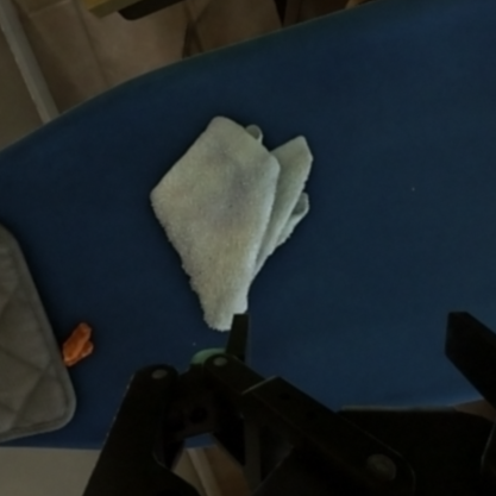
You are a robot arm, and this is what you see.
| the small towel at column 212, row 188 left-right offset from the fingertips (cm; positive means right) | -7.8 |
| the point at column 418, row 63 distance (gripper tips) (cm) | 21.2 |
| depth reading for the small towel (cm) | 26.5 |
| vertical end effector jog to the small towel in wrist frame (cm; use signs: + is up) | +5.4 |
